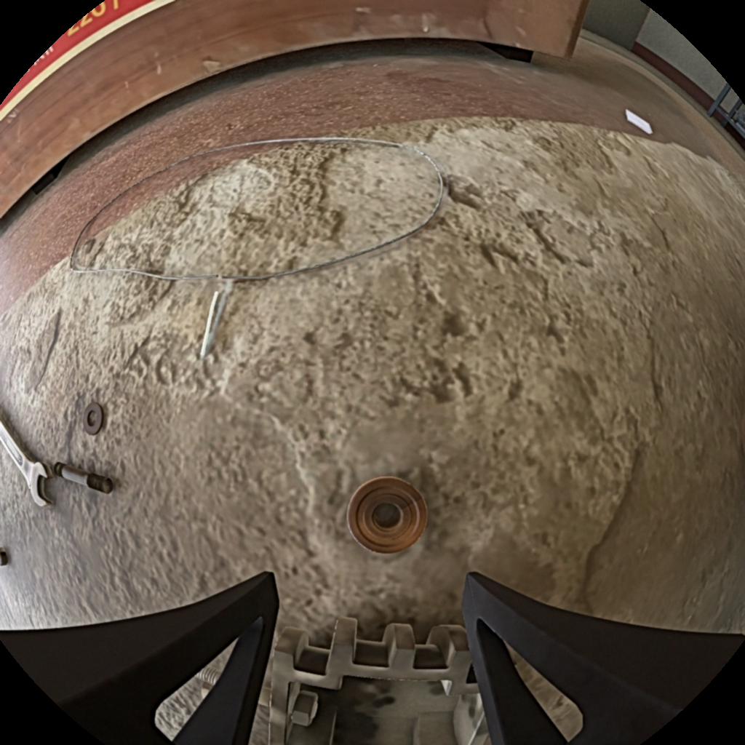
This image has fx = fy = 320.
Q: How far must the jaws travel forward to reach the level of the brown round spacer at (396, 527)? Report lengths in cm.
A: 4.3 centimetres
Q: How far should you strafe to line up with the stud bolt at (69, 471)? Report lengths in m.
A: Left 0.203 metres
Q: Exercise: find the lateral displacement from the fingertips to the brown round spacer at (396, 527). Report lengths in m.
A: Right 0.011 metres
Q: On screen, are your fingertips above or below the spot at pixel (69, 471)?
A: Below
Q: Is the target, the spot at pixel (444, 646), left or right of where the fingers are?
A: Right
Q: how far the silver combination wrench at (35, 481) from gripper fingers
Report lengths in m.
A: 0.266 metres
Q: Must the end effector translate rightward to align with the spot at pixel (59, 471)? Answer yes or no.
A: No
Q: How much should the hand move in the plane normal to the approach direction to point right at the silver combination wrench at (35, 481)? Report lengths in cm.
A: Left 26.0 centimetres, then down 2.3 centimetres
